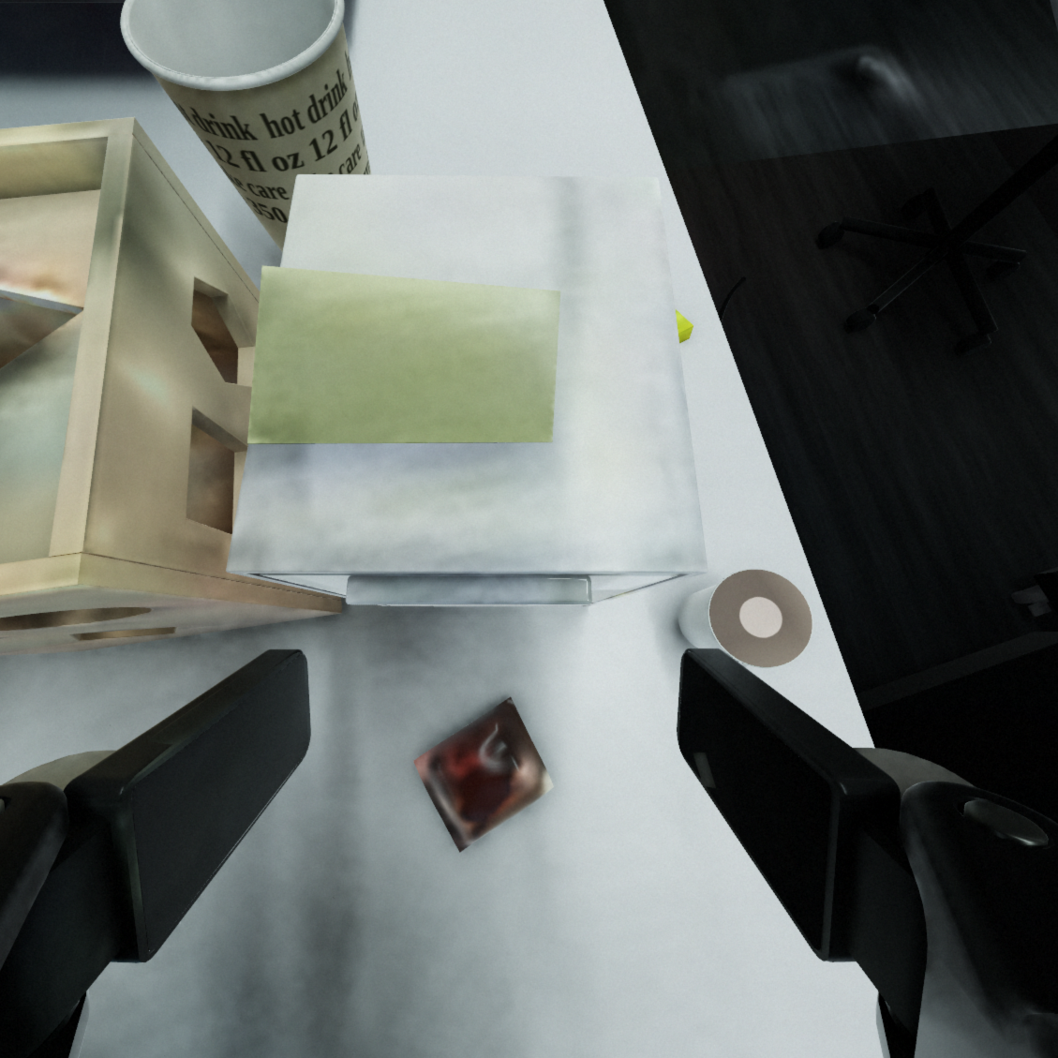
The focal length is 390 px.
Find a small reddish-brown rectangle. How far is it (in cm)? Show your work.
Location: (495, 773)
Endpoints: (435, 806), (533, 743)
Apparent size = sqrt((533 - 435)^2 + (806 - 743)^2) = 117 px
Physical size: about 5.5 cm
Depth = focal length * physical size / apparent size = 390 * 5.5 / 117 = 18.3 cm
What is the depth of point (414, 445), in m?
0.10
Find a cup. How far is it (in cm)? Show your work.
Location: (276, 79)
Endpoints: (192, 129), (343, 14)
Apparent size = sqrt((343 - 192)^2 + (129 - 14)^2) = 190 px
Physical size: about 8.2 cm
Depth = focal length * physical size / apparent size = 390 * 8.2 / 190 = 16.8 cm
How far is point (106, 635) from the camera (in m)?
0.17
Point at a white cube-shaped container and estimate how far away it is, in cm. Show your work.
Location: (384, 453)
Endpoints: (252, 389), (685, 392)
Apparent size = sqrt((685 - 252)^2 + (392 - 389)^2) = 433 px
Physical size: about 11.4 cm
Depth = focal length * physical size / apparent size = 390 * 11.4 / 433 = 10.3 cm
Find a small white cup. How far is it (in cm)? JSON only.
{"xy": [766, 618], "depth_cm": 17.4}
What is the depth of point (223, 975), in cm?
17.8
